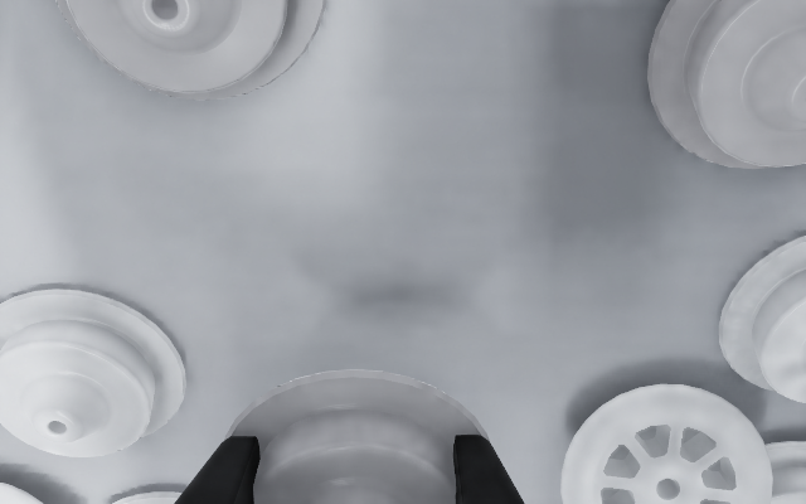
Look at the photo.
Measured left/right from the fingertips, the loose wheel at pixel x=82, y=402 sits 3.6 cm left.
